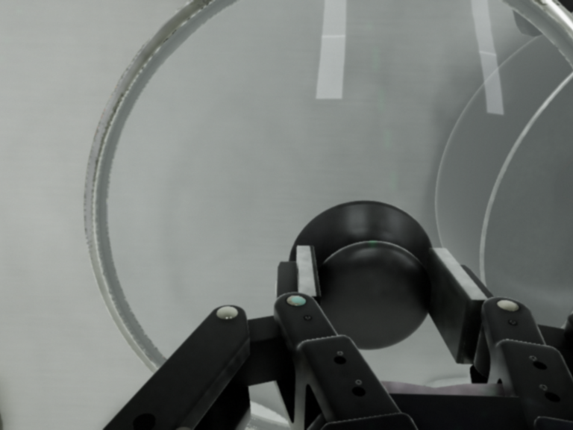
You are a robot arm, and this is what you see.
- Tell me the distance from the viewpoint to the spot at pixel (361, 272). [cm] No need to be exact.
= 15
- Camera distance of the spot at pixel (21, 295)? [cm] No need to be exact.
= 36
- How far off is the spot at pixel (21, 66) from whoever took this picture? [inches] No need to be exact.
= 12
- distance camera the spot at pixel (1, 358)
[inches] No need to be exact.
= 15
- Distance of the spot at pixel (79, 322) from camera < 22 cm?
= no
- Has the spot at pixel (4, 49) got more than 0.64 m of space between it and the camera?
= no
